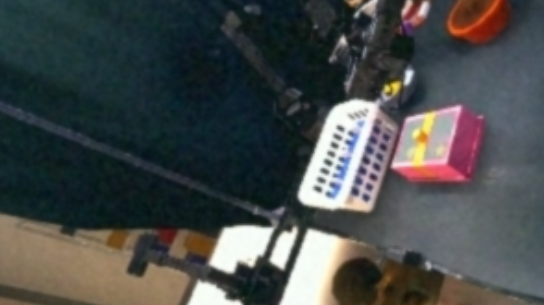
- Which object has the greater depth, the white basket located at (370, 117) or the pink box lid located at (448, 135)?
= white basket
- Order the tree located at (474, 13) and the point at (213, 220) by distance to the camera: which is closest?
= tree located at (474, 13)
- distance the pink box lid located at (448, 135) and the white basket located at (370, 117)
Report lengths in inches.
= 7.7
- nearer the camera? the point at (446, 261) or the point at (224, 47)
= point at (446, 261)
